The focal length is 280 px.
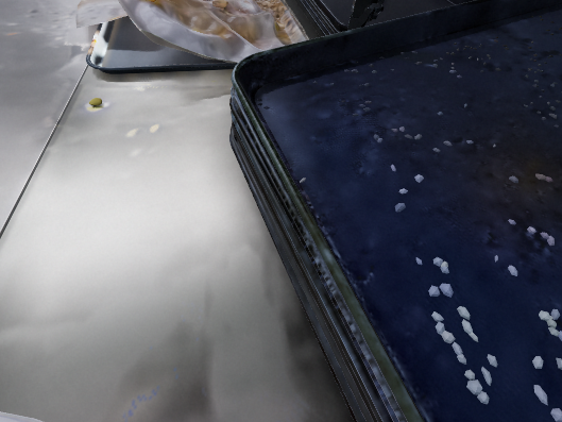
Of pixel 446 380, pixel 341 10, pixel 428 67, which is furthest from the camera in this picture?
pixel 341 10

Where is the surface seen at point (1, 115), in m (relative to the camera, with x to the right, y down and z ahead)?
(-0.368, -0.131, 0.369)

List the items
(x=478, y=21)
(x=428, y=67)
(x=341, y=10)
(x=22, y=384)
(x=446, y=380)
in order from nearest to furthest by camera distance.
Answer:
(x=446, y=380) → (x=22, y=384) → (x=428, y=67) → (x=478, y=21) → (x=341, y=10)

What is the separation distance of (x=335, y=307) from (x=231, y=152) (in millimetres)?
246

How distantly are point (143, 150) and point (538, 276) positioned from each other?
1.299 ft

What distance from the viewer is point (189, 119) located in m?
0.39

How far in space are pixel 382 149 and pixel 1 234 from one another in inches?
14.50

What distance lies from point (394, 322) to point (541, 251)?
0.12m

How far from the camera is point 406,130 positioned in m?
0.25

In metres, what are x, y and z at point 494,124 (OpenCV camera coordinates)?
(0.200, -0.082, 0.246)

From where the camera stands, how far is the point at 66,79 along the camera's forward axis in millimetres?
421

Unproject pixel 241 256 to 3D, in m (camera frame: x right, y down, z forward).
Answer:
(-0.037, 0.041, 0.288)

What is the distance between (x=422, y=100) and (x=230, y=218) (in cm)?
23.5

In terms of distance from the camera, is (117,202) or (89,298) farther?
(117,202)

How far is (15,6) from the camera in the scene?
539 millimetres

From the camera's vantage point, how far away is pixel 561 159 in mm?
223

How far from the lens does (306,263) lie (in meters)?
0.20

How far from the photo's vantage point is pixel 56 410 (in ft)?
0.72

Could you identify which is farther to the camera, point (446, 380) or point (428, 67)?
point (428, 67)

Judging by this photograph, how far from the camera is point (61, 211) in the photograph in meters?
0.30

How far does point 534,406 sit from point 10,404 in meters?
0.32

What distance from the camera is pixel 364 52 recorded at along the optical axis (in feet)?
1.02

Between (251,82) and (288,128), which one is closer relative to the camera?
(288,128)
